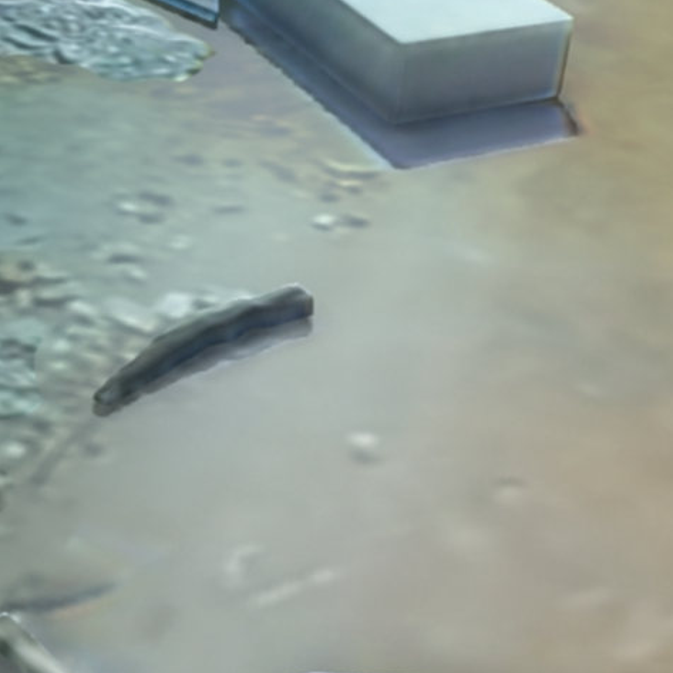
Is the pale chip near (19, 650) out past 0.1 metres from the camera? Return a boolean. true
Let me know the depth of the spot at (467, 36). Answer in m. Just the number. 0.339
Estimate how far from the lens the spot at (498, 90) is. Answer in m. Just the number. 0.352
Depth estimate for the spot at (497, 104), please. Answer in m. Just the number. 0.354
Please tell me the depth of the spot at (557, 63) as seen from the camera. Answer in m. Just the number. 0.358
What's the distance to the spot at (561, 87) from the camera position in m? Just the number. 0.363
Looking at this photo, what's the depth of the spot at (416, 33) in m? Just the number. 0.336
